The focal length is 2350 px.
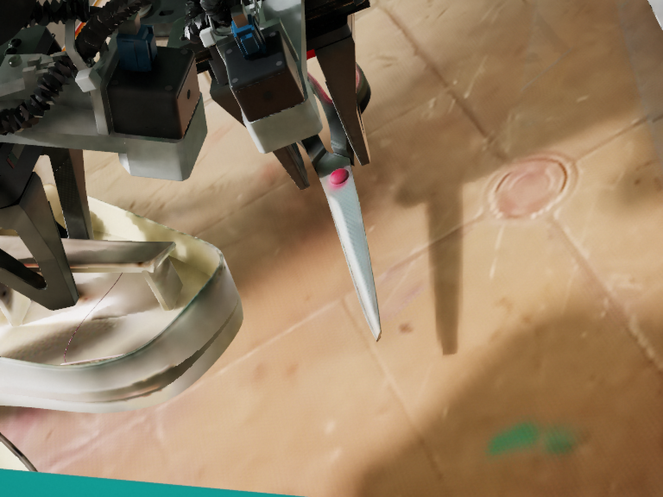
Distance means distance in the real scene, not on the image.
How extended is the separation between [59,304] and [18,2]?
0.601 feet

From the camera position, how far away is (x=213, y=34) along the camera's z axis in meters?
1.10

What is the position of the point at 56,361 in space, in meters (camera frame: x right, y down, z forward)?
(-0.118, 0.049, 1.013)

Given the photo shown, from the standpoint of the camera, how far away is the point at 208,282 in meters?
0.96

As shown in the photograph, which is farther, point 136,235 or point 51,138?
point 136,235

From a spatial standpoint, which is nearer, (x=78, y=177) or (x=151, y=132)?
(x=151, y=132)

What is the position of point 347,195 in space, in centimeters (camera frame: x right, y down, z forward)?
(0.8, -2.7, 119.9)

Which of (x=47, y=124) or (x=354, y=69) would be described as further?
(x=354, y=69)

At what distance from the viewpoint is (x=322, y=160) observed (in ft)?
4.01

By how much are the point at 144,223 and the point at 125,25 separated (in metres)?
0.15

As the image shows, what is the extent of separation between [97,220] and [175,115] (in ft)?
0.53

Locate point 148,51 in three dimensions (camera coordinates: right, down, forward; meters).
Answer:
(-0.071, -0.077, 0.916)

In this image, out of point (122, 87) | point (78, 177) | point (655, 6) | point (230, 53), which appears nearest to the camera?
point (122, 87)

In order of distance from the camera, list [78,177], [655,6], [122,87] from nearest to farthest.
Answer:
[122,87] < [78,177] < [655,6]

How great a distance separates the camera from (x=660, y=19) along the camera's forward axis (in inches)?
46.39

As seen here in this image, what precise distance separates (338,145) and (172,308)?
0.775 ft

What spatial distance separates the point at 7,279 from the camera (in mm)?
1008

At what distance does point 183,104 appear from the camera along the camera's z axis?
92.5 cm

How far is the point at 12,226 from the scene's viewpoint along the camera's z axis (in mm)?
964

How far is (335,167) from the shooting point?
3.987 feet

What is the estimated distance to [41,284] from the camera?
1012 millimetres

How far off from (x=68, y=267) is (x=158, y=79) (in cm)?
12.1

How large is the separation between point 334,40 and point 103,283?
0.20 meters
